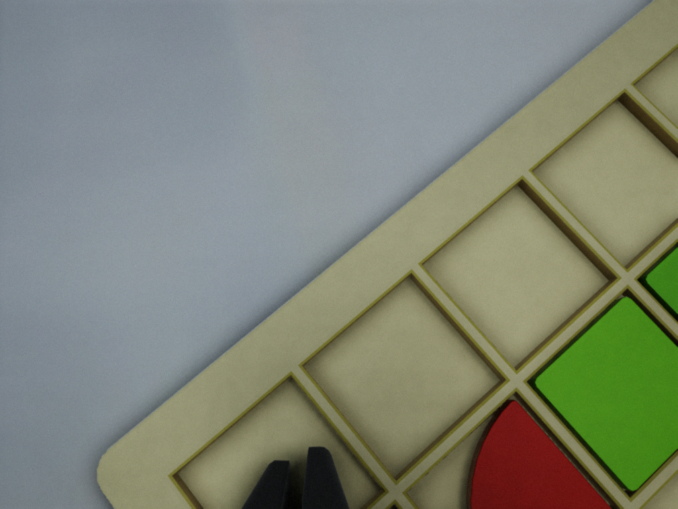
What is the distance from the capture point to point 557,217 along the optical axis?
11.4 cm

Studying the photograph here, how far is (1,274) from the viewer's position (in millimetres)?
118

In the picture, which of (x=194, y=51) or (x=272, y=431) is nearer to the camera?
(x=272, y=431)

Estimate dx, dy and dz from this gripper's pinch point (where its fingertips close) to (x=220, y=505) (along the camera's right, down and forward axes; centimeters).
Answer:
(-1.4, 0.6, 0.3)

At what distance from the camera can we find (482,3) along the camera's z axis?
13.3cm

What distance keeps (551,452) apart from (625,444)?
0.013 m

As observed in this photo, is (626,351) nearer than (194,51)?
Yes

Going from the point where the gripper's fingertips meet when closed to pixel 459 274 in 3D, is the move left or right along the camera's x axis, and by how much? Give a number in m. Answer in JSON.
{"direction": "right", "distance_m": 0.030}

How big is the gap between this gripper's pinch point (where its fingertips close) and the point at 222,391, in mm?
20

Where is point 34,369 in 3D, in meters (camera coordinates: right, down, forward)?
(-0.059, 0.022, 0.114)

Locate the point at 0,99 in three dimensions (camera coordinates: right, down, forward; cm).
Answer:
(-7.3, -3.3, 12.7)

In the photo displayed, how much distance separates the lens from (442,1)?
0.438 ft

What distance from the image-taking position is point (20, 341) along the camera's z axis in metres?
0.115

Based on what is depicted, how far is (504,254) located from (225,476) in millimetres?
67

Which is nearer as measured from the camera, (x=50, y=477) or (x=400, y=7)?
(x=50, y=477)

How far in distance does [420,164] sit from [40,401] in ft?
0.292

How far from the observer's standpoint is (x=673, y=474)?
0.103 m

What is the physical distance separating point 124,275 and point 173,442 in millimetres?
35

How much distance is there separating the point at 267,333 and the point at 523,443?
5.0cm

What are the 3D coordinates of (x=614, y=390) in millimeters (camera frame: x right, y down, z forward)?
(50, 24, 106)

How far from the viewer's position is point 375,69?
5.09 inches

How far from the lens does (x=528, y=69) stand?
13.0cm

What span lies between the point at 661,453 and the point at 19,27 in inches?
6.14

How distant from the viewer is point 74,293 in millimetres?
117
